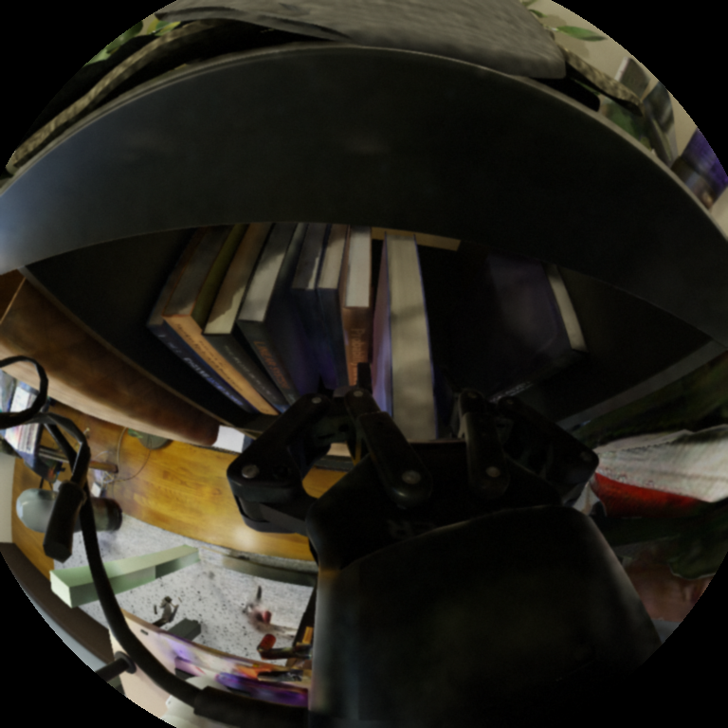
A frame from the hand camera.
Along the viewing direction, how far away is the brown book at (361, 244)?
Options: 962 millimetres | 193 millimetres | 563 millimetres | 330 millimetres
193 millimetres
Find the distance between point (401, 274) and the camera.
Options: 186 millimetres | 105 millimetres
186 millimetres
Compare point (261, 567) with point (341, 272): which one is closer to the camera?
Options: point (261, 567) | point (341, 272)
point (341, 272)
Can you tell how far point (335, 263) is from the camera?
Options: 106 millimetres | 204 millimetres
204 millimetres
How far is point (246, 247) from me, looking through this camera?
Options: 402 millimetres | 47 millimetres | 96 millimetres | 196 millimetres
196 millimetres
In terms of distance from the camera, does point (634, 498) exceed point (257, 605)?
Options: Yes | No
No
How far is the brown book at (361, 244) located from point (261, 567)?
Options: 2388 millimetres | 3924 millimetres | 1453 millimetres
1453 millimetres
